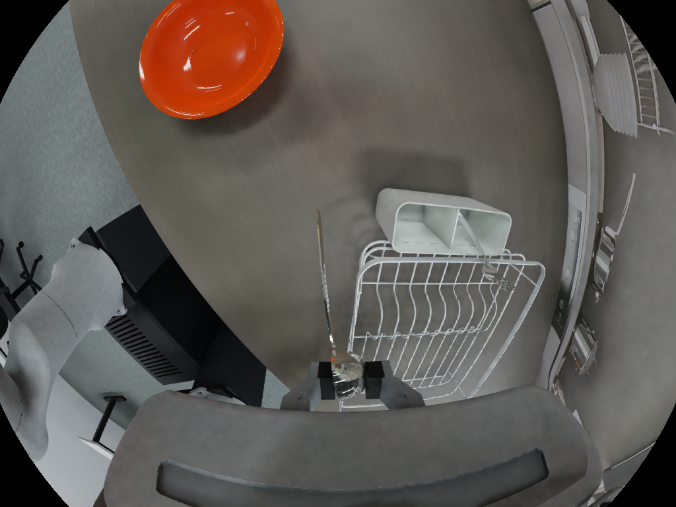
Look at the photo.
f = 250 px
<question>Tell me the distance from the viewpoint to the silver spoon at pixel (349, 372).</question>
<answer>approx. 121 mm</answer>
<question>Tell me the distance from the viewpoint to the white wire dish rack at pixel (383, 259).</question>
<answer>approx. 263 mm</answer>
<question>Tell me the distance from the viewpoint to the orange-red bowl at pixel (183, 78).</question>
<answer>approx. 219 mm</answer>
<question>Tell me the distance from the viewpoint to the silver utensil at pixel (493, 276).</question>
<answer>approx. 247 mm</answer>
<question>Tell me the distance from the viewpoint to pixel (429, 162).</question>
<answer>approx. 312 mm</answer>
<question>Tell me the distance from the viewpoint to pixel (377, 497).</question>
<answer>approx. 55 mm</answer>
